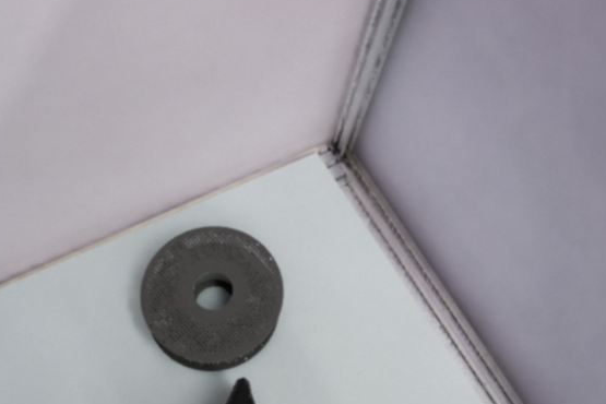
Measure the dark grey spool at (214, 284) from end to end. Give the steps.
Physical size ≈ 21.0 cm
Opposite edges: (187, 367), (233, 229)
Size in pixels = √((233 − 187)² + (367 − 229)²) = 145 px
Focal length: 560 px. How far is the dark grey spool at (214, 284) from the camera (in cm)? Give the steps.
Depth = focal length × physical size ÷ size in pixels = 560 × 21.0 ÷ 145 = 81.1 cm
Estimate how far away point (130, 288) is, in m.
0.852
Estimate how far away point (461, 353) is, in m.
0.894
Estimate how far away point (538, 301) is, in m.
0.751
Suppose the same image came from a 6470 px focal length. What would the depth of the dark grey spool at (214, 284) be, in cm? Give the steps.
Depth = focal length × physical size ÷ size in pixels = 6470 × 21.0 ÷ 145 = 937.0 cm
